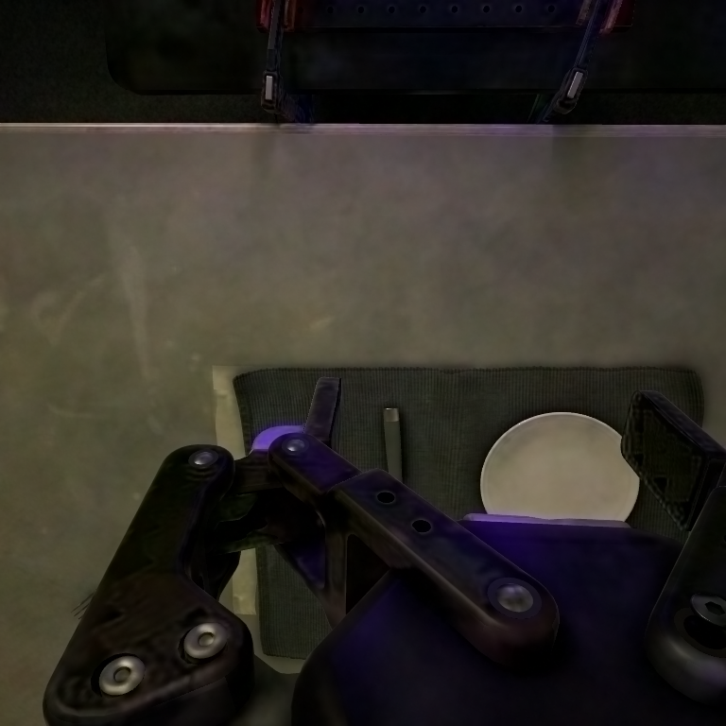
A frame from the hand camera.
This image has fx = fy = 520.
<question>In 3D, how far are the fingertips from the spot at (406, 15) in centimeters? A rough figure will do. Number only.</question>
<answer>39</answer>
<question>Lateral shift needed to align the end effector with the spot at (148, 410) in centimeters? A rough figure will do. Number only. Count left as positive.</question>
<answer>26</answer>
<question>What's the move from fingertips to the spot at (149, 198), per gripper axis in centimeters? A rough figure will do. Number only. Count left and up and forward as positive.</question>
<answer>(24, 3, 33)</answer>
<question>How far in the gripper's pointing direction does the spot at (148, 410) lie beyond the fingertips in centimeters? A rough figure will do. Number only.</question>
<answer>30</answer>
